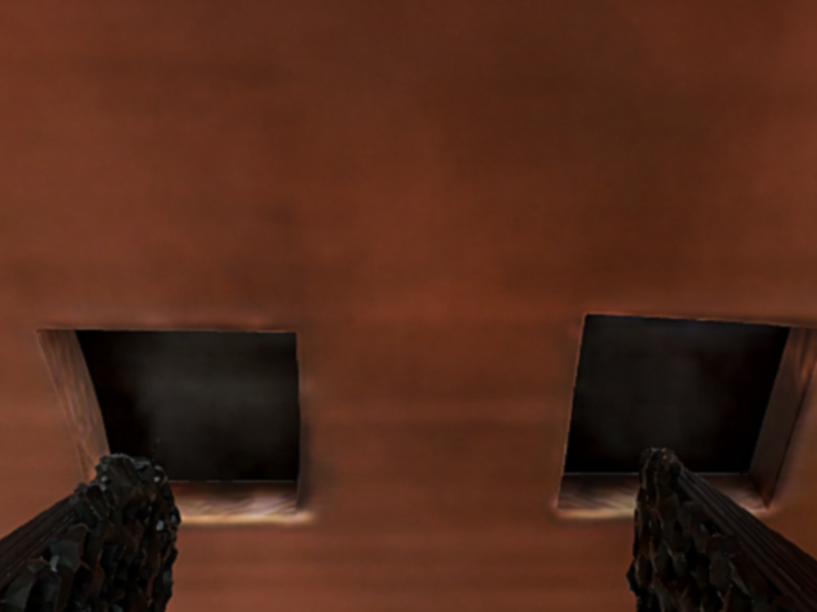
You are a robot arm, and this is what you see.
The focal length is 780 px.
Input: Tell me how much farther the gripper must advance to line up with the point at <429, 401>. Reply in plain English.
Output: About 13 millimetres.
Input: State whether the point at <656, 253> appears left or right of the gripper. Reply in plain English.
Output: Hmm, right.
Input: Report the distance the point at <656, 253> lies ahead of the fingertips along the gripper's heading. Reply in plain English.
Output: That'd be 13 millimetres.
